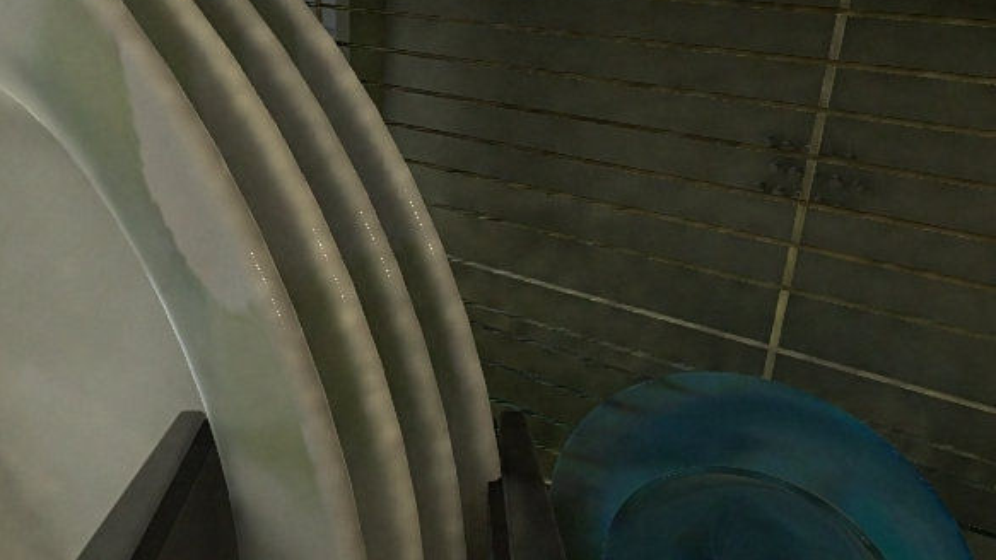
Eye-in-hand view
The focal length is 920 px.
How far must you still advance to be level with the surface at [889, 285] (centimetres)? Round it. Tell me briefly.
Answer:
31 cm or so.
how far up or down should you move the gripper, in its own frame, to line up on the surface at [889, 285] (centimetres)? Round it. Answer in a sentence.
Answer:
Go 7 cm down.
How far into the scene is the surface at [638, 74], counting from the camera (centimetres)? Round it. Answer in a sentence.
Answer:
It's 50 cm away.
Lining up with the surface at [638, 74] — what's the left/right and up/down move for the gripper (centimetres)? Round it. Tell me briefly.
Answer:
12 cm to the right and 2 cm up.
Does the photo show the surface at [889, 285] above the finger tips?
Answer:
Yes.
